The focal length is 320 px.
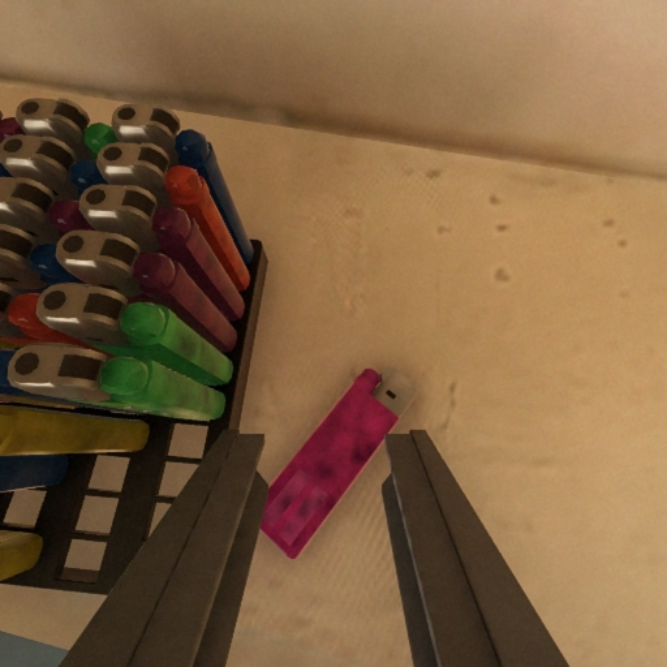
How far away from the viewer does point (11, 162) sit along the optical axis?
0.080m

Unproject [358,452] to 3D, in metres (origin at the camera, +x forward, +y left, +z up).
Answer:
(0.121, -0.010, -0.045)

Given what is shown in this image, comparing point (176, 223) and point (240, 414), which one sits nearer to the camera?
point (176, 223)

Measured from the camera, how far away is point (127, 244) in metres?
0.073

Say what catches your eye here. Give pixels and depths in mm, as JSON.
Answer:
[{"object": "magenta lighter", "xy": [332, 463], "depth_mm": 120}, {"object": "yellow lighter", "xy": [86, 434], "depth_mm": 90}]

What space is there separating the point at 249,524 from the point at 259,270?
10.1cm

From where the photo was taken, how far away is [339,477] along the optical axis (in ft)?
0.389

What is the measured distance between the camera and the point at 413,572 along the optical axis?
0.228 feet

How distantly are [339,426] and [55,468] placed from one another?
0.099 m

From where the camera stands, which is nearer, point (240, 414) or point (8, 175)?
point (8, 175)

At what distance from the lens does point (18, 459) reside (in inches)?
3.91

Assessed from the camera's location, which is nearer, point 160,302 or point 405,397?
point 160,302

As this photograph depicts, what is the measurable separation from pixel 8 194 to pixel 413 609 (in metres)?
0.128

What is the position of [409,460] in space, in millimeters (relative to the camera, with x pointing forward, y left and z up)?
(83, -20, -33)

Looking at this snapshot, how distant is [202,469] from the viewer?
0.257 feet

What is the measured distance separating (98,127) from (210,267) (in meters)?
0.048

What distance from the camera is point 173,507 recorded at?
6.8 cm

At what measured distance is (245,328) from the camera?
0.438 feet
